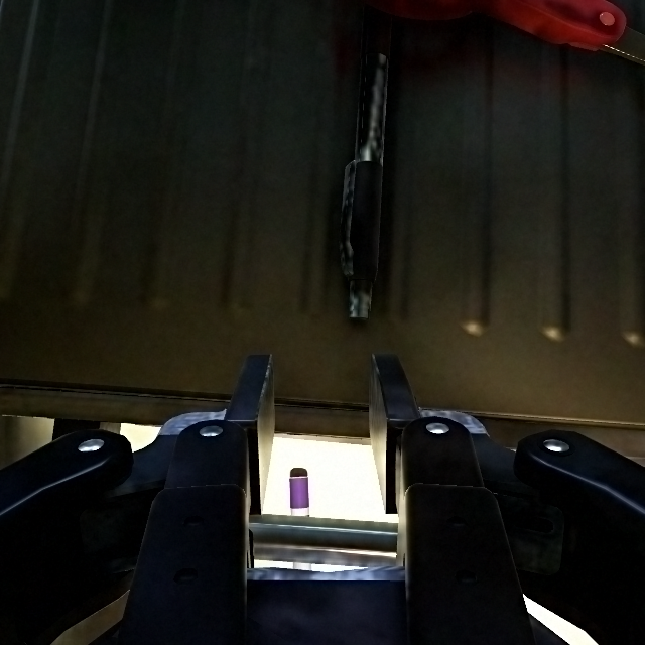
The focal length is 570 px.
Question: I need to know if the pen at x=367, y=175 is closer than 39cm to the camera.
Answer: Yep

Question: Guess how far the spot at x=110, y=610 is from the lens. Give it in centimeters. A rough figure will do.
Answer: In camera coordinates, the spot at x=110, y=610 has a depth of 42cm.

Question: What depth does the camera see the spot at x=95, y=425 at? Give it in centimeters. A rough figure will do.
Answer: Seen from the camera, the spot at x=95, y=425 lies at a depth of 20cm.

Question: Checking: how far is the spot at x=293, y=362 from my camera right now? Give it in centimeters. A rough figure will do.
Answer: The distance between the lens and the spot at x=293, y=362 is 20cm.

